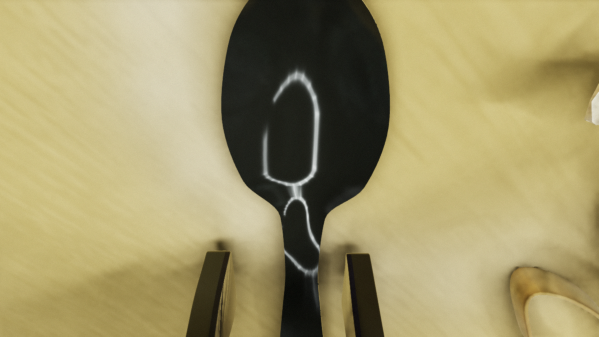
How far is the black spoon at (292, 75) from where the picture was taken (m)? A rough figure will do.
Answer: 0.11 m
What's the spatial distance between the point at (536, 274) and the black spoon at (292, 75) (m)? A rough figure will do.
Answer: 0.09 m
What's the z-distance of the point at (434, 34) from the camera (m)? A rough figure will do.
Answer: 0.10 m
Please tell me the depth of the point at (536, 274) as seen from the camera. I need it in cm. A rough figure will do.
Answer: 14 cm
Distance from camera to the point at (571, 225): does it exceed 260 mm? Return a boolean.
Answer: false
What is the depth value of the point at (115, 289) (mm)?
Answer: 149 mm
